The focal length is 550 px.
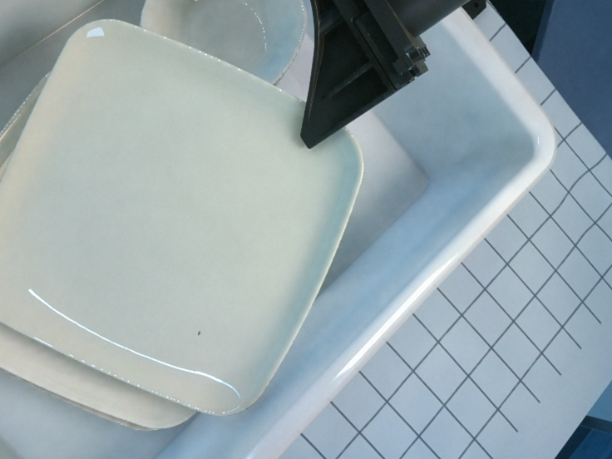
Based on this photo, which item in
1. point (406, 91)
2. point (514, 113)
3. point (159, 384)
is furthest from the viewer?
point (406, 91)

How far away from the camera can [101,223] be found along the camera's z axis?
16.07 inches

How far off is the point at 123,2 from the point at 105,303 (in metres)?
0.282

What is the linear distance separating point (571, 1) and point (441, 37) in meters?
0.565

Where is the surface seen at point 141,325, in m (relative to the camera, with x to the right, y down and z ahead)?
(-0.122, 0.072, 0.411)

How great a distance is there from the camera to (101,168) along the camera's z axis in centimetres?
40.7

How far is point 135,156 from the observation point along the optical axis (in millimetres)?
408

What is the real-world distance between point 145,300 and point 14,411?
0.152 m

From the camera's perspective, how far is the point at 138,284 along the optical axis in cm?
41.0

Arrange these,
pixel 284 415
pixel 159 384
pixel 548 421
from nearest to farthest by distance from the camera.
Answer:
pixel 284 415, pixel 159 384, pixel 548 421

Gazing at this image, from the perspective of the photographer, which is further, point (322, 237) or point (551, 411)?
point (551, 411)

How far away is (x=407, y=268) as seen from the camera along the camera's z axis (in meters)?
0.425

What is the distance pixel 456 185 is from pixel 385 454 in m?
0.266

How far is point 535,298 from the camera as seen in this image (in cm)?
60.4

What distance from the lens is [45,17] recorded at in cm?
46.4

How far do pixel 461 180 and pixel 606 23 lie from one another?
22.64 inches

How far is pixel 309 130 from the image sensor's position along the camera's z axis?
1.292 ft

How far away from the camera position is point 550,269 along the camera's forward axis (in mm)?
614

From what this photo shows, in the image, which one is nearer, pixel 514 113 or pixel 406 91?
pixel 514 113

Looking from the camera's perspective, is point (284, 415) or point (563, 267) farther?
point (563, 267)

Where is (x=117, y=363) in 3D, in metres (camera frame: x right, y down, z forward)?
(-0.138, 0.098, 0.403)

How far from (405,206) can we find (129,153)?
27.9cm

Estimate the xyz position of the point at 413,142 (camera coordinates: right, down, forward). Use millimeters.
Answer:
(107, -87, 552)
